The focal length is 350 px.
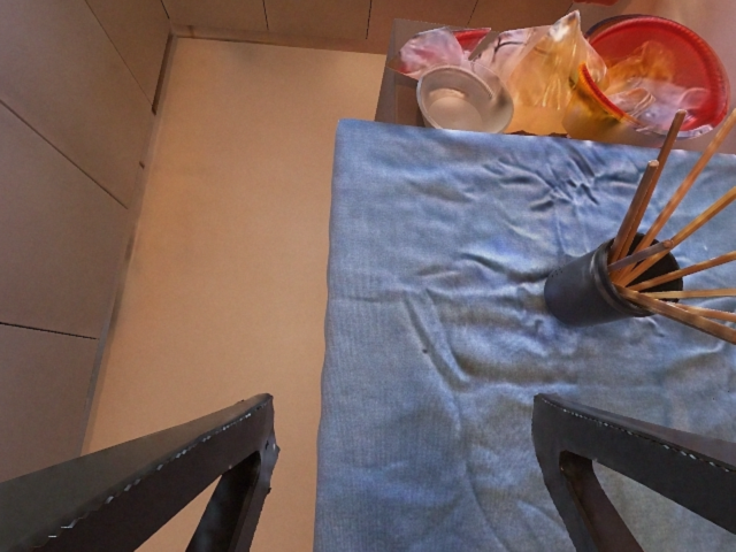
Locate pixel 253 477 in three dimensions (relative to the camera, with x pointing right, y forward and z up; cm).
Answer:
(-2.4, 7.1, -4.2)

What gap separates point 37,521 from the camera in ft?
0.09

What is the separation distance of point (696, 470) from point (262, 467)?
73 mm

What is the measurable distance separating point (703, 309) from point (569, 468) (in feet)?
1.05

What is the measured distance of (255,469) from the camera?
0.07 metres

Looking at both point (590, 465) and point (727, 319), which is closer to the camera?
point (590, 465)

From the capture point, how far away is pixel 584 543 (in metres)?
0.07

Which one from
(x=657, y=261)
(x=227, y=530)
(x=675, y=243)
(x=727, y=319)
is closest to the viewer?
(x=227, y=530)

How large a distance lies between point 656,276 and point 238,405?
426 millimetres

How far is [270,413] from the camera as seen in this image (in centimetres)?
8.2

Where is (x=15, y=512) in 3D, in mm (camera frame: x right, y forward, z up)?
(-30, 30, -20)

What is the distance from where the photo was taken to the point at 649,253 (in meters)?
0.23

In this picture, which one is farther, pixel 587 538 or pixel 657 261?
pixel 657 261

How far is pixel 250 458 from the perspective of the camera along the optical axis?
73 millimetres

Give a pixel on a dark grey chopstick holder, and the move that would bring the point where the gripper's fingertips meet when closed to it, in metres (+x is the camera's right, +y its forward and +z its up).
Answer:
(583, 290), offset (0.210, 0.265, 0.021)

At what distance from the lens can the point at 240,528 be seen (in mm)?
64

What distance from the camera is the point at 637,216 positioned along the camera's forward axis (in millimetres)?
307

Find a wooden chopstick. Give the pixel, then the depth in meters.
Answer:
(657, 281), 0.336 meters
